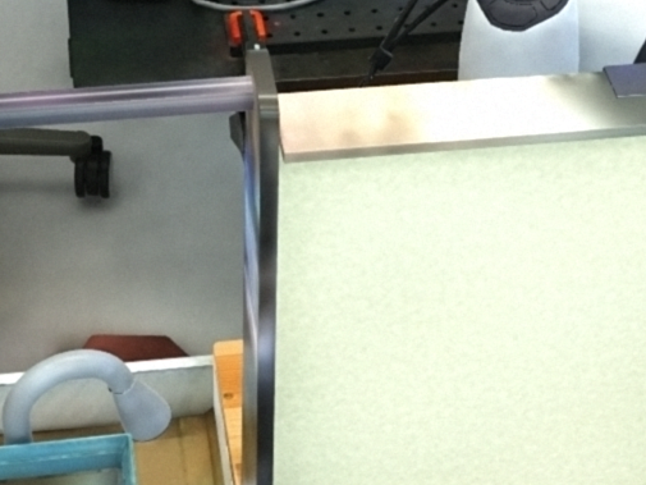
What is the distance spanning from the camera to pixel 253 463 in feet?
4.433

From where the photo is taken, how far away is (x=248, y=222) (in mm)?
1231

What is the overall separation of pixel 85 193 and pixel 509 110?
1.482 metres

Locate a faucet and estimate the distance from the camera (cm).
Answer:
[132, 410], 140.1 cm

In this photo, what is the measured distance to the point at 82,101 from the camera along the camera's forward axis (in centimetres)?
111.9

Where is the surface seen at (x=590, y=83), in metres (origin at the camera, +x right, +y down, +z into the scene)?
(0.168, -0.100, 1.199)

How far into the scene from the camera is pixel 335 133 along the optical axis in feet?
3.786

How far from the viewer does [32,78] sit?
2.798 metres

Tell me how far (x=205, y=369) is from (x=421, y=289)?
42.8cm

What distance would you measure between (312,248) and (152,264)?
1.312 metres

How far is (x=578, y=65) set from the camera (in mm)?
1412

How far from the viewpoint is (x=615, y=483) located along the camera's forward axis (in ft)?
4.832

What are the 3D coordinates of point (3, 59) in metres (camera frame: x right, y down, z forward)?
(-0.470, -0.269, 2.827)

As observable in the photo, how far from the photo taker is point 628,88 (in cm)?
119.5
